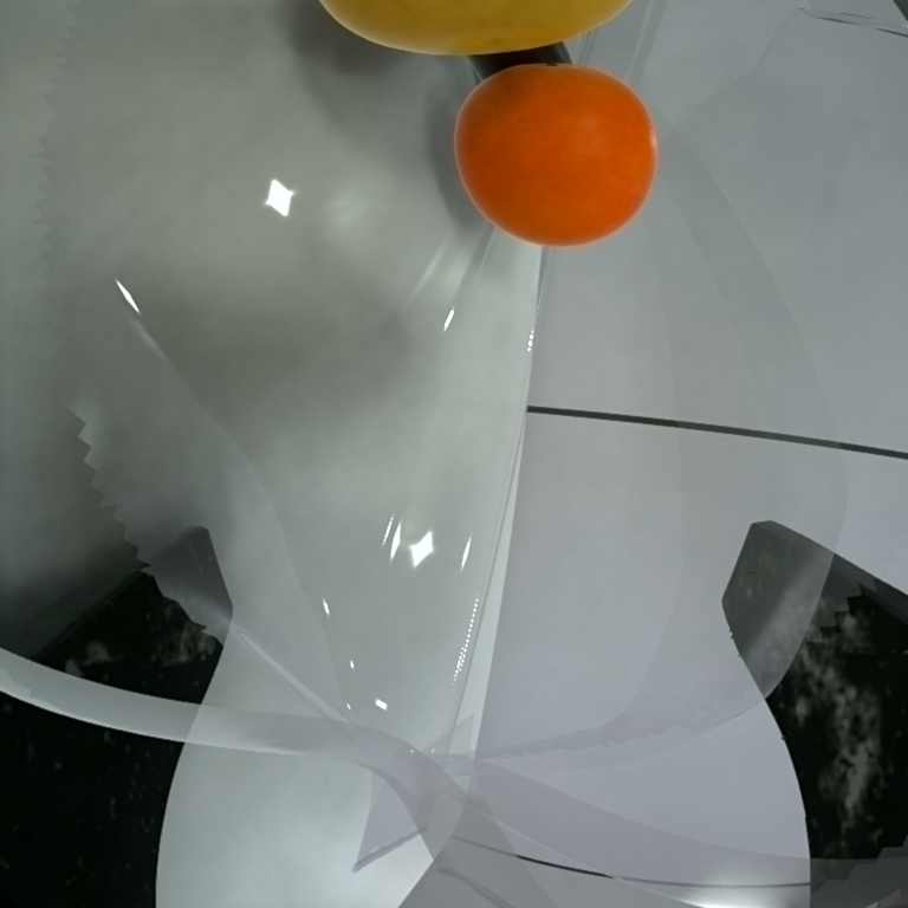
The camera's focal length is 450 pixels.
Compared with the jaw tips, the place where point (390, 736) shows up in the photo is lower.
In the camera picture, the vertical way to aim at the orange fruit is up.
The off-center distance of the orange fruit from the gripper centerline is 1.5 centimeters right.
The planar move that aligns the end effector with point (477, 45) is 0.1 centimeters left and 10.5 centimeters up.
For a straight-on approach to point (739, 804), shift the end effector 22.4 centimeters right and 30.1 centimeters down.
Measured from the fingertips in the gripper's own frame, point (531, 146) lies 1.8 centimeters right, 9.0 centimeters up and 8.1 centimeters forward.
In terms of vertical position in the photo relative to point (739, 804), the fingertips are further up.
